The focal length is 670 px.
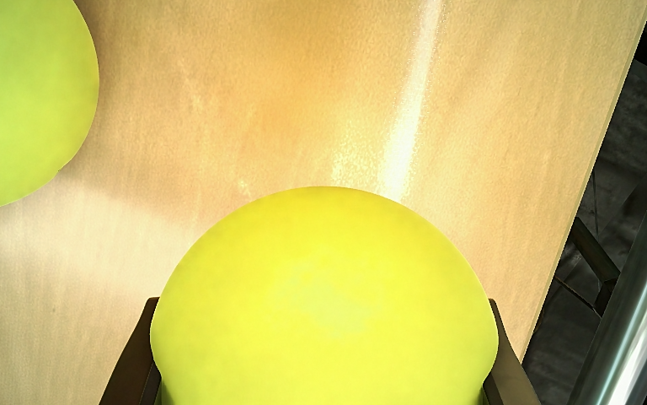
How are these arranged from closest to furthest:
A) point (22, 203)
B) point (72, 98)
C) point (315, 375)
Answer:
point (315, 375), point (72, 98), point (22, 203)

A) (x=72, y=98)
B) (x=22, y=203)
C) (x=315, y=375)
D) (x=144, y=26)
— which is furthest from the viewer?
(x=22, y=203)

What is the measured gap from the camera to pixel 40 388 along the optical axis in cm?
22.1

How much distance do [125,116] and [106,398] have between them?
10.2cm

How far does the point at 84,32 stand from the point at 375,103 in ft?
0.244

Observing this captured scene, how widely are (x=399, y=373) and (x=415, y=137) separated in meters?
0.104

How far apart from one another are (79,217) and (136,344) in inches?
3.91

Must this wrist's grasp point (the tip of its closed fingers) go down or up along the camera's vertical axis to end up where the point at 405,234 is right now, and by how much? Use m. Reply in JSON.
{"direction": "up", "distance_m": 0.018}

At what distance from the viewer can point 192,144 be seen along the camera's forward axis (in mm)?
183

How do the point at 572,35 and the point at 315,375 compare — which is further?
the point at 572,35

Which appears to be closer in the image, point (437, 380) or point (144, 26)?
point (437, 380)

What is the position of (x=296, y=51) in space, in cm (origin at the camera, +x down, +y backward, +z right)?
(-3.9, -17.2, -0.7)

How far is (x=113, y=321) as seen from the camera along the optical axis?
0.209 metres

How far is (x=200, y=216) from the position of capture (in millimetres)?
193

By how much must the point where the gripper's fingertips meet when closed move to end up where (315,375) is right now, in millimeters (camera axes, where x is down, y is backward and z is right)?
(0, 39, -1)

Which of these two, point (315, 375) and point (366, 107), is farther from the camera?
point (366, 107)

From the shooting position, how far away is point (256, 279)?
0.304ft

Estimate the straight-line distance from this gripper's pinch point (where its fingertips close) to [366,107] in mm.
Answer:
72

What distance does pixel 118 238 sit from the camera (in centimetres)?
19.6

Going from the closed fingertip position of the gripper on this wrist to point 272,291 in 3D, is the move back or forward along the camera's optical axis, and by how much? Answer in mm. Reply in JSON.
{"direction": "back", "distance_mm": 35}

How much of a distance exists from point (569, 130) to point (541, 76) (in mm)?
18

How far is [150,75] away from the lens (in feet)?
0.572

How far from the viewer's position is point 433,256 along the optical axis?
3.92 inches

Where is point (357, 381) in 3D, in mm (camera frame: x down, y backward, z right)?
(23, -87, 4)

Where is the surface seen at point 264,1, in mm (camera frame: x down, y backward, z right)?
(-50, -166, -15)

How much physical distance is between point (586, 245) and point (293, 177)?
41.1 centimetres

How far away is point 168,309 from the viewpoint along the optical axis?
0.331ft
